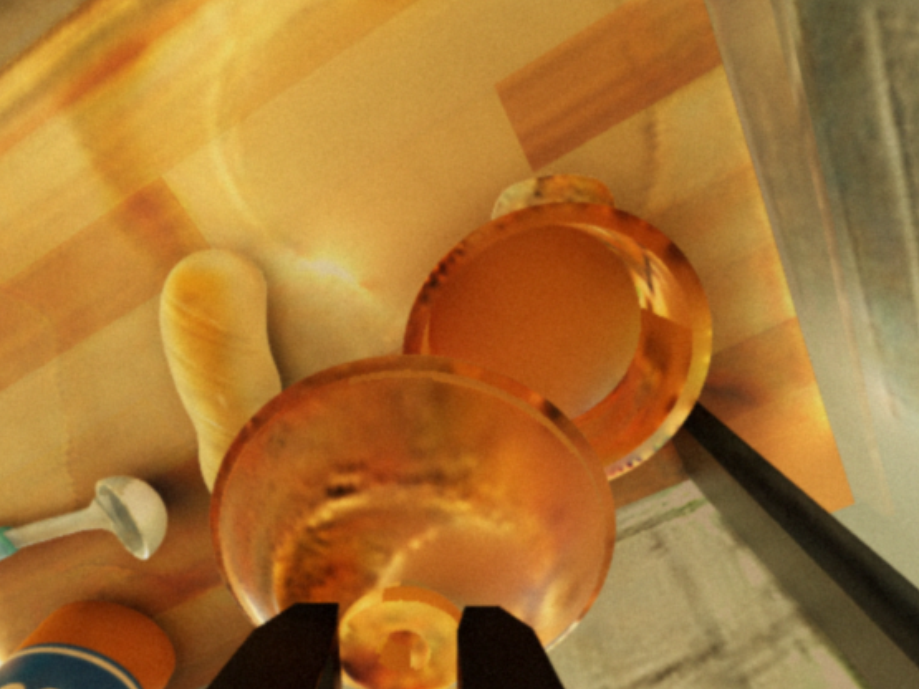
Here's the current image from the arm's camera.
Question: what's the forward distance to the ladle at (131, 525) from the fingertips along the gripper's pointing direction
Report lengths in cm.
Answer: Around 10.5 cm to go.

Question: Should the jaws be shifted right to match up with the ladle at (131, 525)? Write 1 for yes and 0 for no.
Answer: 0

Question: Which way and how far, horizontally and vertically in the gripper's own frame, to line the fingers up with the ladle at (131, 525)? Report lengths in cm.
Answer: Go 12.5 cm to the left and 4.0 cm down.

